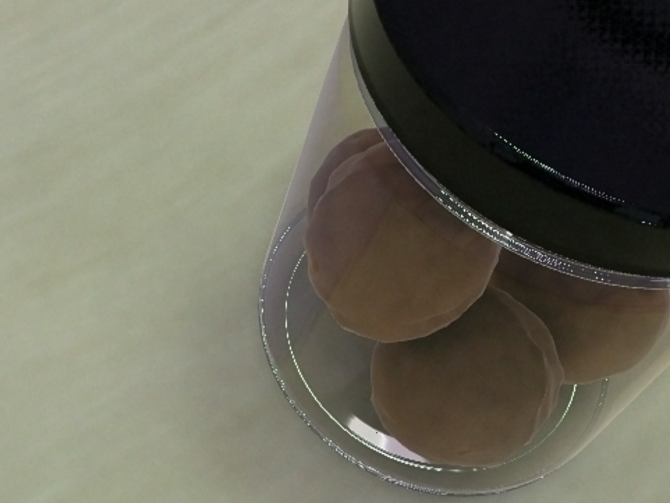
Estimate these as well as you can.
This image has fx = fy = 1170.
> Out of the surface at x=312, y=471 and the surface at x=114, y=92, which is closer in?
surface at x=312, y=471
> Distance between the surface at x=226, y=80 and the surface at x=312, y=471 please
Report lengths in inches. A rough figure will do.
4
> What's the range from the camera to the surface at x=616, y=456 in inches? A rough figure will do.
10
> I need the actual distance from the surface at x=616, y=456 to the surface at x=236, y=255, not the on-screen one. Report lengths in inches. A rough figure will do.
4
> the camera and the surface at x=24, y=80 less than 26 inches apart? (Y/N)
Y
> How far is the surface at x=226, y=80 from where the picture was taken in inches? A rough figure will do.
11
> the depth at the surface at x=236, y=255 in inches? A rough figure will do.
10
